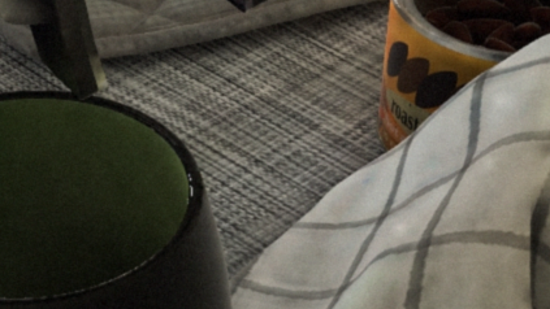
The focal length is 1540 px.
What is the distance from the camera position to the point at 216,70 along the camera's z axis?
0.613m

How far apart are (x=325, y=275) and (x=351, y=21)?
18.1 centimetres

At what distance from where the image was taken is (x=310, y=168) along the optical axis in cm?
56.5

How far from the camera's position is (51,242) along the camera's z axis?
1.485 ft

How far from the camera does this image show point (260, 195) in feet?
1.808

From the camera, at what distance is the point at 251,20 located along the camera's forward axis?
626 mm

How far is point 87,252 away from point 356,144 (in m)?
0.154

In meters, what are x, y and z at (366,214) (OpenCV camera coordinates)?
(0.030, 0.020, 0.513)

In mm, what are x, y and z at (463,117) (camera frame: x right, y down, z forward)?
(59, -12, 493)

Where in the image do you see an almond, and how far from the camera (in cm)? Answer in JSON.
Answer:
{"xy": [489, 7], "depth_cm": 57.7}

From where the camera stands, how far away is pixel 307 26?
2.105 ft

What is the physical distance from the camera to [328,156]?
57.1cm

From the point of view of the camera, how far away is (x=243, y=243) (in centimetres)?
53.0

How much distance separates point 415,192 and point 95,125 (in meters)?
0.123
